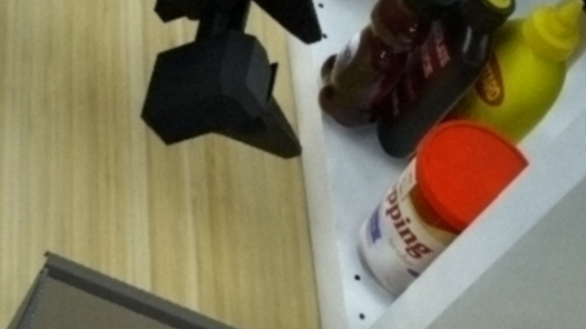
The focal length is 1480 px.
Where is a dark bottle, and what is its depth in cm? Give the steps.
Pixel: (385, 39)
Edge pixels: (346, 41), (399, 75)
Apparent size = sqrt((399 - 346)**2 + (75 - 41)**2) = 63 px
True size ~ 4.8 cm
Depth = focal length * true size / apparent size = 1480 * 4.8 / 63 = 112.8 cm
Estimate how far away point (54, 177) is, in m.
1.040
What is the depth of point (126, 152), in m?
1.079
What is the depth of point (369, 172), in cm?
111.9
